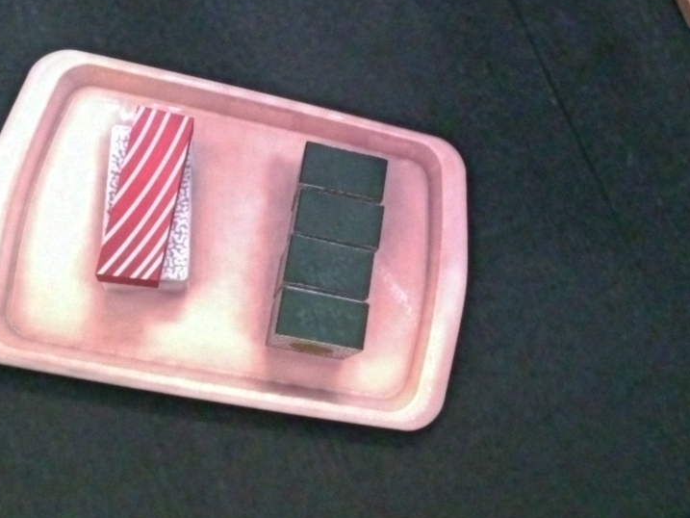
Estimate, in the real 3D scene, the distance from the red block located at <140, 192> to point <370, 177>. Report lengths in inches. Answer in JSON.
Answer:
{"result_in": 4.0}
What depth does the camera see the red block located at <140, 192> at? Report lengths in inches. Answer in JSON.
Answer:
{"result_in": 10.6}
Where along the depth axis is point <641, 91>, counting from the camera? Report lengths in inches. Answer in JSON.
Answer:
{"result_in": 15.6}
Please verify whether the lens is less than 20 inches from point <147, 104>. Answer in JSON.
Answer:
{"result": true}
